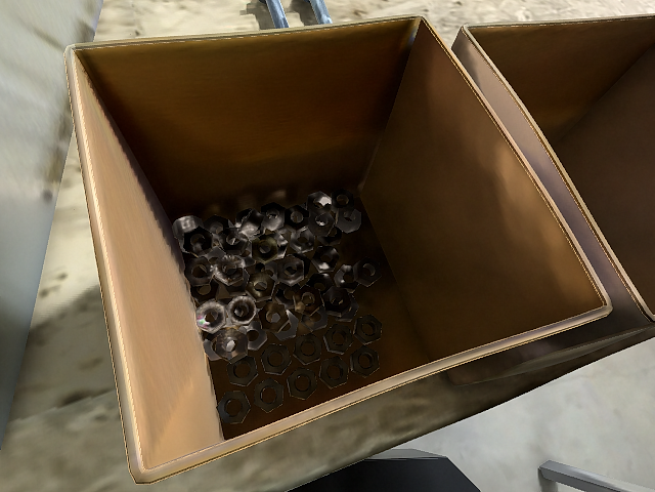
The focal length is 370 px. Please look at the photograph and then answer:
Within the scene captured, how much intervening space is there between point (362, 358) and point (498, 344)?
108 millimetres

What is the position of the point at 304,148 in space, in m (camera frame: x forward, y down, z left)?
(0.165, -0.043, 0.010)

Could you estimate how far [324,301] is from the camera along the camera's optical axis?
178mm

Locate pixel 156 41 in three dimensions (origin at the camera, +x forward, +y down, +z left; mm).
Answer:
(105, -57, 48)

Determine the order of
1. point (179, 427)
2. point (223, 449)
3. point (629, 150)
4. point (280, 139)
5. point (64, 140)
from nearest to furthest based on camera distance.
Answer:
point (223, 449) < point (179, 427) < point (280, 139) < point (629, 150) < point (64, 140)

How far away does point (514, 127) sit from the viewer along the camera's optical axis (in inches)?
4.56

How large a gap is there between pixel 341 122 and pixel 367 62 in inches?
1.14

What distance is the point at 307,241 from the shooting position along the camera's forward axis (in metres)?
0.20

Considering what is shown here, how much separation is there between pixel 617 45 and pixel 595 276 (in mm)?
132

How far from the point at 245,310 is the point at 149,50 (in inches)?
4.64

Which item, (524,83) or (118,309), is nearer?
(118,309)

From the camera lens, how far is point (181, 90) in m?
0.12

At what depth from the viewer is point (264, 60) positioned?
4.79 inches

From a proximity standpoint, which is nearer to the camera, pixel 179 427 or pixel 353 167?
pixel 179 427

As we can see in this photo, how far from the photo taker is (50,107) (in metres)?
0.20

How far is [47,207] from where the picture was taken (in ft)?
0.62

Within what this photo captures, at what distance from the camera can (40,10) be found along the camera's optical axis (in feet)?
0.62

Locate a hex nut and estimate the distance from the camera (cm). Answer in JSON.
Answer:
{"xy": [269, 292], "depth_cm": 17.6}
